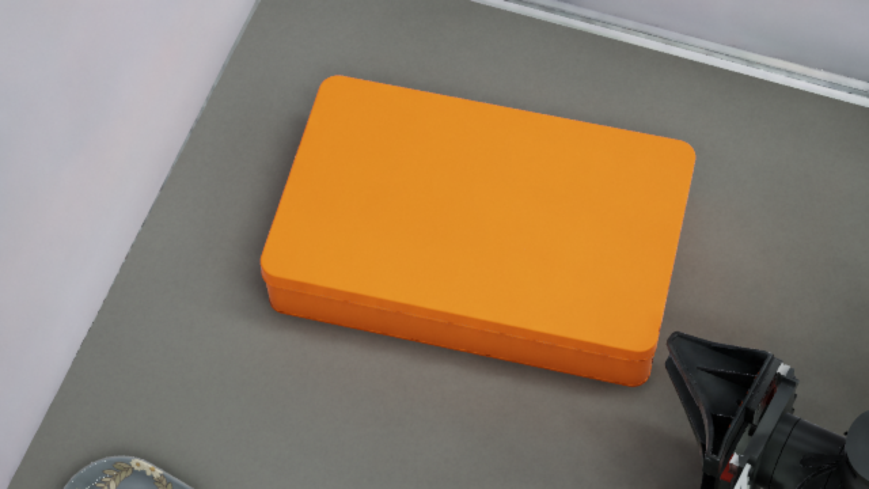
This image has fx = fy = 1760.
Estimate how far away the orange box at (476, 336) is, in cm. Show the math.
Physical size: about 31.3 cm
Opposite edges: (268, 296), (650, 370)
Apparent size = sqrt((650 - 268)^2 + (370 - 296)^2) = 389 px
Depth = focal length * physical size / apparent size = 1760 * 31.3 / 389 = 141.6 cm
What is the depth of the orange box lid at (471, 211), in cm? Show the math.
Physical size: about 32.1 cm
Opposite edges: (289, 173), (676, 254)
Apparent size = sqrt((676 - 289)^2 + (254 - 173)^2) = 395 px
Depth = focal length * physical size / apparent size = 1760 * 32.1 / 395 = 143.0 cm
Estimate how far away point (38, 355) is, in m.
1.378
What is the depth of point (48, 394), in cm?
141.9
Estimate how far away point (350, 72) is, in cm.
157.4
